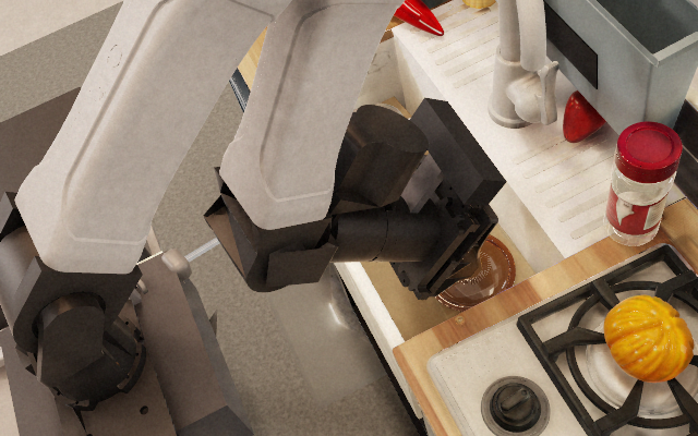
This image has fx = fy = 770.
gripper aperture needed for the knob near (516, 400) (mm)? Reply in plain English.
36 mm, roughly.
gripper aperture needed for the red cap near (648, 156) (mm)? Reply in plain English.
43 mm, roughly.
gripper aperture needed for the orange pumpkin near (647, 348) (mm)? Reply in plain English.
54 mm, roughly.
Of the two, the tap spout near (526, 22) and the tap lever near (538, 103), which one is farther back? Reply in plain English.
The tap lever is deeper.
